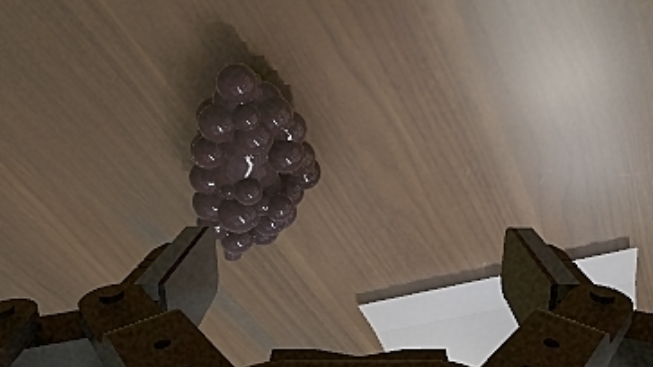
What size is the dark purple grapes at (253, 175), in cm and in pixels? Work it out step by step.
Real span ≈ 8.9 cm
Opposite edges: (196, 110), (293, 221)
Span in pixels = √((293 − 196)² + (221 − 110)²) = 147 px
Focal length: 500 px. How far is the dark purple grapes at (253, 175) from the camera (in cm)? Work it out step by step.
Depth = focal length × real span / span in pixels = 500 × 8.9 / 147 = 30.3 cm
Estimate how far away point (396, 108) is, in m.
0.31
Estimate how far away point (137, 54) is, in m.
0.29
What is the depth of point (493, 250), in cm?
38.3
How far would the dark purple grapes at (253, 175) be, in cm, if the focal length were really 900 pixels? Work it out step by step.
Depth = focal length × real span / span in pixels = 900 × 8.9 / 147 = 54.5 cm
